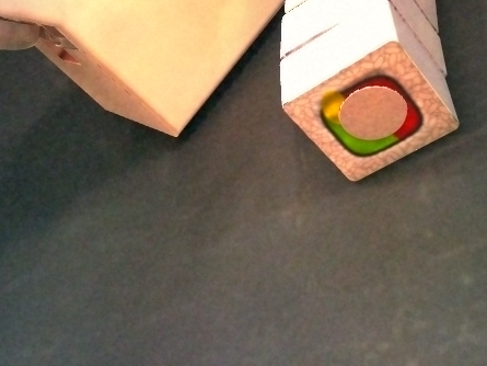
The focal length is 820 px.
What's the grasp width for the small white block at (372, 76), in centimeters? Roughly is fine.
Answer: 4
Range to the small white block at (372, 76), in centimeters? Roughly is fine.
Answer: 22
